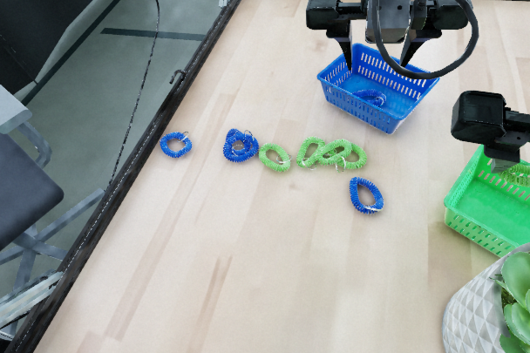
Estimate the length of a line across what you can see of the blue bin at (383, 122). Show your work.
Real size ≈ 15.5 cm
Edges: (329, 63), (416, 107)
Apparent size = √((416 − 329)² + (107 − 63)²) = 97 px
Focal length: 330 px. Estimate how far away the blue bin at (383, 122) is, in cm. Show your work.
Depth = focal length × real size / apparent size = 330 × 15.5 / 97 = 52.7 cm
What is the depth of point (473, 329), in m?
0.276
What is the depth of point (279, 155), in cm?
50.9
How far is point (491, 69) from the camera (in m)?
0.577
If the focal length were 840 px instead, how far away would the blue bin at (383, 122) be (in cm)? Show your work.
Depth = focal length × real size / apparent size = 840 × 15.5 / 97 = 134.2 cm
